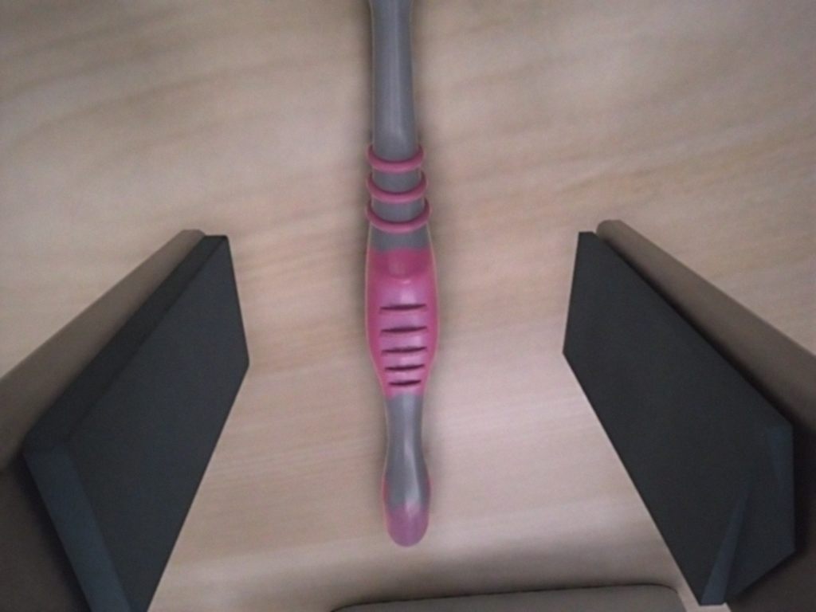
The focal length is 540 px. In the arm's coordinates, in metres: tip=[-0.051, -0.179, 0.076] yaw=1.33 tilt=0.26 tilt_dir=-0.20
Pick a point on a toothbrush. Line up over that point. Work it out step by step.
Toothbrush: at (409, 290)
Spot straight below the gripper: (402, 274)
Offset right in the picture ≈ 0.002 m
Offset up in the picture ≈ -0.004 m
Picture right, in the arm's axes = (cos(yaw), sin(yaw)) = (cos(1.33), sin(1.33)) = (0.238, 0.971)
Picture up, in the arm's axes = (-sin(yaw), cos(yaw)) = (-0.971, 0.238)
Move = offset right * picture right + offset up * picture up = 0.002 * (0.238, 0.971) + (-0.004) * (-0.971, 0.238) = (0.004, 0.001) m
New position = tip + move = (-0.051, -0.179) + (0.004, 0.001) = (-0.047, -0.178) m
Distance to move = sqrt(0.004^2 + 0.001^2) = 0.004 m
Lined up to begin with (within 0.02 m)? 0.004 < 0.02, so yes
